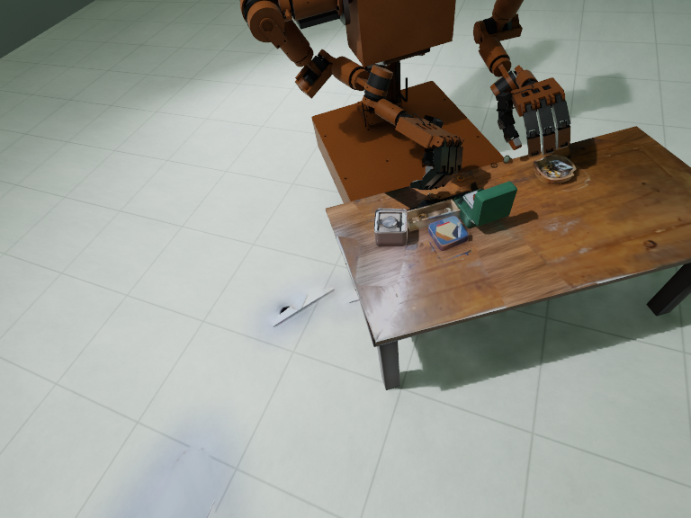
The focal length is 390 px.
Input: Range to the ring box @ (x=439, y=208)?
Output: 116.5 centimetres
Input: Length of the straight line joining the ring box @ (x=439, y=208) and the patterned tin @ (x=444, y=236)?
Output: 11.8 centimetres
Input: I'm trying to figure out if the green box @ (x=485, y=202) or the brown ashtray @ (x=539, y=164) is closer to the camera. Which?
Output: the green box
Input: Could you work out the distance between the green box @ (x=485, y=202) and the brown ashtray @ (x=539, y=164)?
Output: 36.4 centimetres
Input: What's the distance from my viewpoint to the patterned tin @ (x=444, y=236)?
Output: 108.9 centimetres
